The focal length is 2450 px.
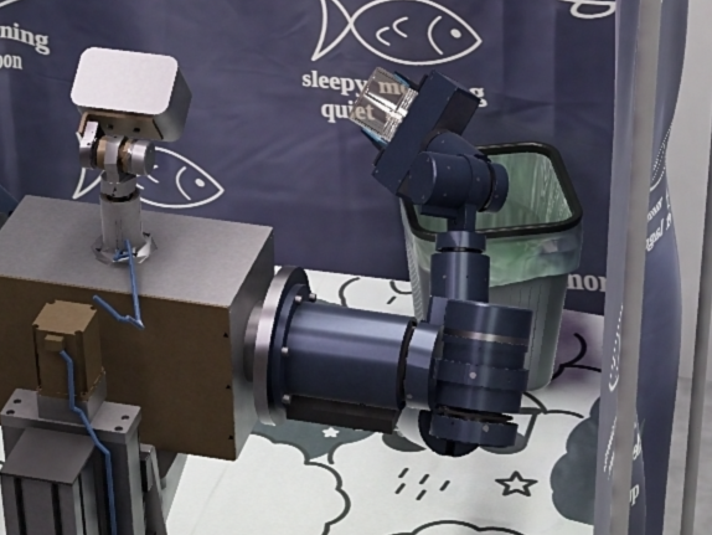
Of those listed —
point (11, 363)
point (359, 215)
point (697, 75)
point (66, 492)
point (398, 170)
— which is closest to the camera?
point (66, 492)

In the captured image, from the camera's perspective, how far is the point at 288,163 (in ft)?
11.634

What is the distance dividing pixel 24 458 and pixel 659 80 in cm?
86.5

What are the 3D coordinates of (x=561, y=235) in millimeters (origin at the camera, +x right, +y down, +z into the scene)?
(269, -42, 3206)

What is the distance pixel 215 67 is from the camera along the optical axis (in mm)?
3470

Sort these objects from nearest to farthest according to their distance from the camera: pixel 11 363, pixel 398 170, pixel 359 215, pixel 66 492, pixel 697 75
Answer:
1. pixel 66 492
2. pixel 11 363
3. pixel 398 170
4. pixel 359 215
5. pixel 697 75

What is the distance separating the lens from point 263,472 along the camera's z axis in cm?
322.1

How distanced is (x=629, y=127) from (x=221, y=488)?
920 mm

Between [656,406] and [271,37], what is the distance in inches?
29.19

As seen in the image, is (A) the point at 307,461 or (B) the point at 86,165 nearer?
(B) the point at 86,165

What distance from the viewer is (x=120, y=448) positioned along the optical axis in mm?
2538

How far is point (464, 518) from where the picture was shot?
3135 mm

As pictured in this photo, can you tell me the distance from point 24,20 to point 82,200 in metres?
0.295

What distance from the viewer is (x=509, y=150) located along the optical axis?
337.3 cm

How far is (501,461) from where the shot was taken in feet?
10.614

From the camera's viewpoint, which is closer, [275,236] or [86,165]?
[86,165]

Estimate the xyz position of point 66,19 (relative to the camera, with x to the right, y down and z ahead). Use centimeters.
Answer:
(-41.4, -35.5, 350.0)

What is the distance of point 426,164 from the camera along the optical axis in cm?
295.0

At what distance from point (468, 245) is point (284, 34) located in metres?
0.607

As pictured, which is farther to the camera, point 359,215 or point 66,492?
point 359,215

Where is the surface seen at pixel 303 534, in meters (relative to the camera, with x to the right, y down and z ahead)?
(-0.067, 0.339, 3.111)

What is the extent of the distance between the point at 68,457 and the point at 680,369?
2.347m

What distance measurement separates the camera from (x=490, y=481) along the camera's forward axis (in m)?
3.200
